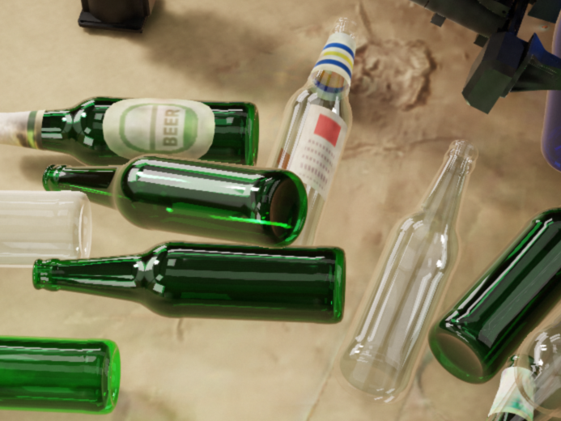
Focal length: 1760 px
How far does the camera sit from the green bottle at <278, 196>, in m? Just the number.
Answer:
1.43
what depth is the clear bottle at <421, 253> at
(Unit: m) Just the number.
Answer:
1.45
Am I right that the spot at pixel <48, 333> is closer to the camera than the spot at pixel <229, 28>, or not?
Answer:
yes
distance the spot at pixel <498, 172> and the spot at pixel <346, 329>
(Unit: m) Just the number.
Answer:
0.22
